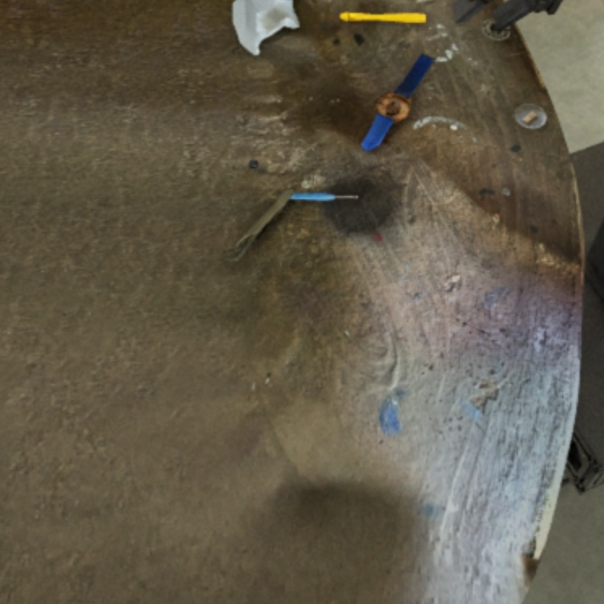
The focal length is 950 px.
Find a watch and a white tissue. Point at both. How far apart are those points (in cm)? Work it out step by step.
Watch: pixel (407, 86), depth ≈ 106.7 cm
White tissue: pixel (267, 20), depth ≈ 111.0 cm
Difference in the image plane ≈ 18.5 cm
Depth difference = 111.0 - 106.7 = 4.3 cm
Straight-line distance = sqrt(difference in the image plane^2 + depth difference^2) = sqrt(18.5^2 + 4.3^2) = 19.0 cm
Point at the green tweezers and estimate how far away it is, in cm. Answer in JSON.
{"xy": [248, 240], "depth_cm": 94.6}
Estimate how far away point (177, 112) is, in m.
1.032
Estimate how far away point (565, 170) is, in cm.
102.4
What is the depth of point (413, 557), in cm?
80.7
